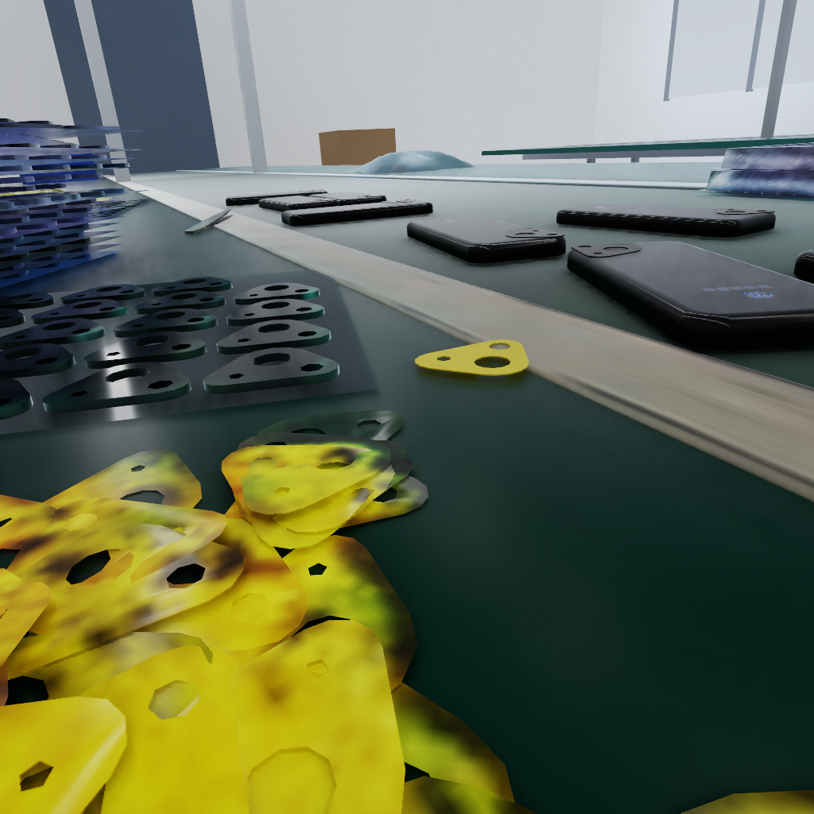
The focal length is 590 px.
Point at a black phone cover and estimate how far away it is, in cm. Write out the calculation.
Position in the image: (302, 215)
Edges: (282, 219), (432, 205)
Apparent size = √((432 - 282)² + (219 - 205)²) = 151 px
Actual size ≈ 11.6 cm
Distance from the camera = focal length × actual size / apparent size = 590 × 11.6 / 151 = 45.3 cm
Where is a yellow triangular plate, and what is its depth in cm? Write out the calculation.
Position in the image: (517, 360)
Edges: (416, 357), (527, 357)
Apparent size = 527 - 416 = 111 px
Actual size ≈ 2.5 cm
Distance from the camera = focal length × actual size / apparent size = 590 × 2.5 / 111 = 13.3 cm
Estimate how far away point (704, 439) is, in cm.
9.5
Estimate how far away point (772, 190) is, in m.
0.443
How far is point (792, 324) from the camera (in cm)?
13.7
